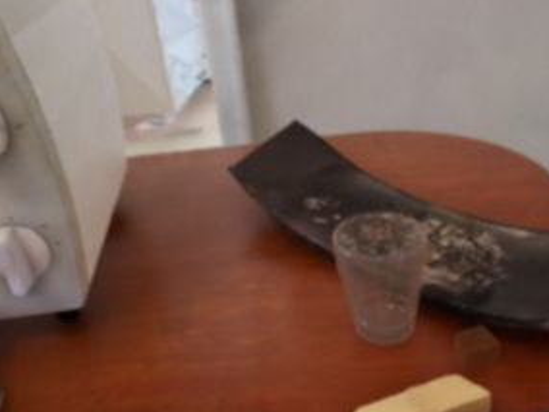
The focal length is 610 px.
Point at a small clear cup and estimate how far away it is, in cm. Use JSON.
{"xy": [370, 271], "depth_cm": 31.4}
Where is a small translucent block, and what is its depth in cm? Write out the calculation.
Location: (468, 349)
Edge pixels: (454, 355), (498, 341)
Apparent span = sqrt((498 - 454)^2 + (355 - 341)^2) = 46 px
True span ≈ 2.4 cm
Distance = focal length * true span / apparent span = 610 * 2.4 / 46 = 31.8 cm
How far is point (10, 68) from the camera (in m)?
0.298
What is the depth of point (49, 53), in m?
0.361
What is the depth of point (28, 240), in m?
0.343
